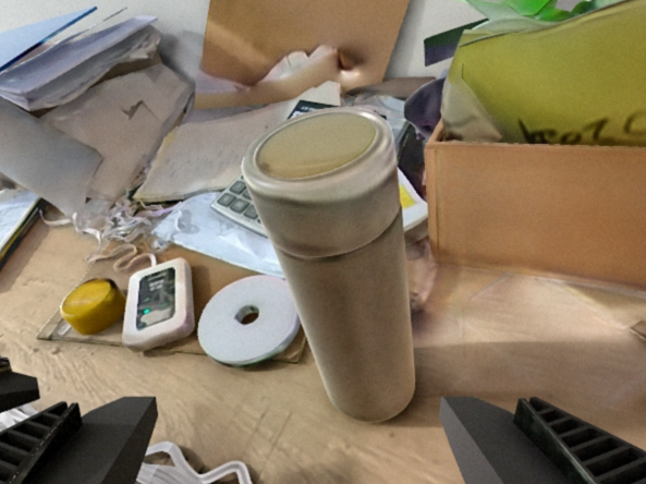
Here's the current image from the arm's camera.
Using the gripper's own axes, the move from the fingertips to the orange-brown open container at (x=564, y=207) is 18 cm to the right, 2 cm up and 15 cm forward.
The distance from the camera to the white rounded rectangular box at (x=154, y=319) is 36 cm.
The move that takes the tool tip to the surface at (x=525, y=202), in its own frame, is 16 cm to the right, 2 cm up and 16 cm forward.
In the left-right direction, the white rounded rectangular box at (x=154, y=319) is displaced from the claw by 12 cm to the left.
